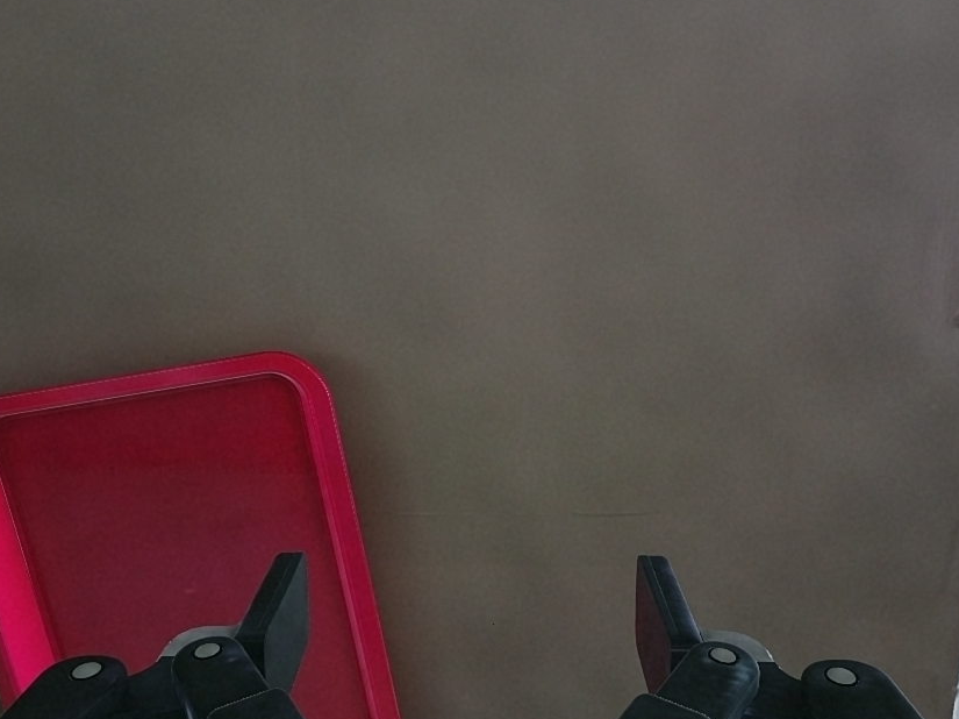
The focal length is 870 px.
Q: What vertical offset, in the gripper frame, lies between the spot at pixel (x=625, y=8) and the gripper's approach axis, in cm? Answer in a sentence.
A: From the hand camera's perspective, the spot at pixel (x=625, y=8) is offset from the gripper centerline by 18.6 centimeters up.
Q: Along the approach direction, how far must the gripper still advance to reach the spot at pixel (x=441, y=156), in cm? Answer in a sentence.
A: Along where the gripper points, the separation between its tips and the spot at pixel (x=441, y=156) is 37.6 centimeters.
Q: How far forward must the end effector still travel before its fingertips draw even with the spot at pixel (x=187, y=226), in cm? Answer in a sentence.
A: Moving straight along its axis, the tool tip reaches the level of the spot at pixel (x=187, y=226) after 37.6 centimeters.
Q: What two moves in the plane perpendicular to the gripper's axis would put the TCP in line with the spot at pixel (x=441, y=156), in cm? Answer in a sentence.
A: To center the spot at pixel (x=441, y=156) on the tool axis, the gripper moves 2.6 centimeters to the left and 9.6 centimeters up.
Q: how much left or right till im lined up with the spot at pixel (x=187, y=226)
(in cm) Answer in a sentence.
A: The off-center distance of the spot at pixel (x=187, y=226) from the gripper centerline is 19.1 centimeters to the left.
Q: How far sideways must you move the gripper to be aligned with the spot at pixel (x=625, y=8), in cm? Answer in a sentence.
A: Centering the tool tip on the spot at pixel (x=625, y=8) calls for a sideways translation of 8.9 centimeters to the right.
